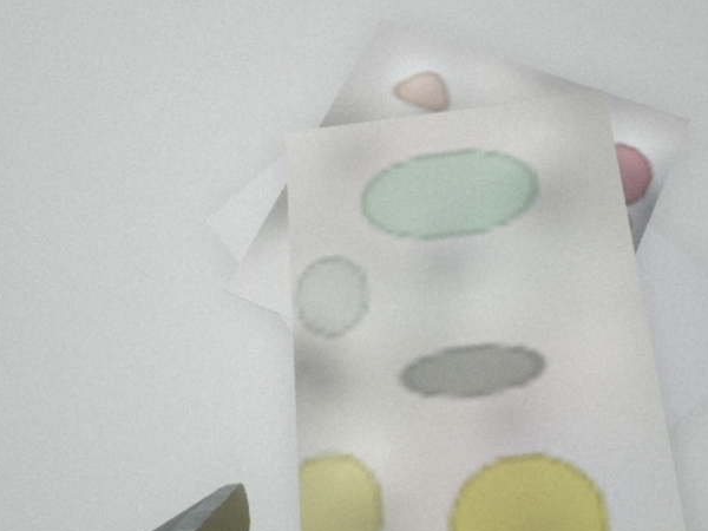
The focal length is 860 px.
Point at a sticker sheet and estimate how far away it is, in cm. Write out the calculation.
Position in the image: (531, 312)
Opposite edges: (295, 384), (656, 370)
Size in the image = √((656 − 295)² + (384 − 370)²) = 361 px
Real size ≈ 7.2 cm
Distance = focal length × real size ÷ size in the image = 860 × 7.2 ÷ 361 = 17.2 cm
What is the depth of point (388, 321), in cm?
17.7
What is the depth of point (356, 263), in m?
0.18
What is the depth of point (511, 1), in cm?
21.5
